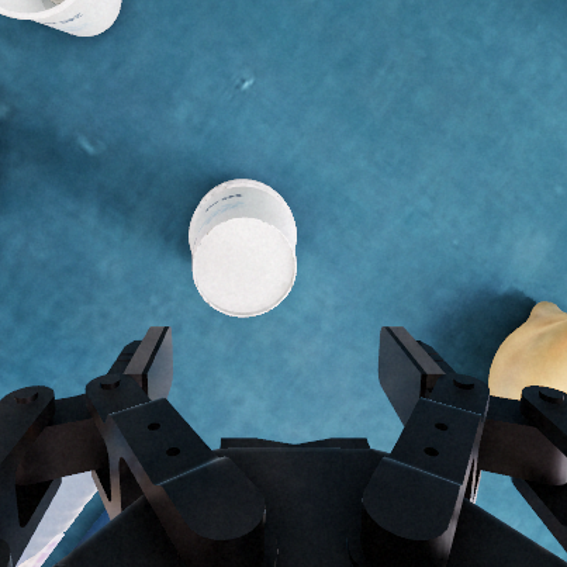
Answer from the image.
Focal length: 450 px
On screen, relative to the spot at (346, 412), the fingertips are higher.
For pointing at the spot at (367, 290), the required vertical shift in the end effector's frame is down.
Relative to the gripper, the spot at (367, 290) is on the right.
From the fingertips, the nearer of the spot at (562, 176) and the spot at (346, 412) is the spot at (346, 412).
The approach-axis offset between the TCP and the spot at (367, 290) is 19cm.
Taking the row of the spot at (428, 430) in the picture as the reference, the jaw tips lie above it.
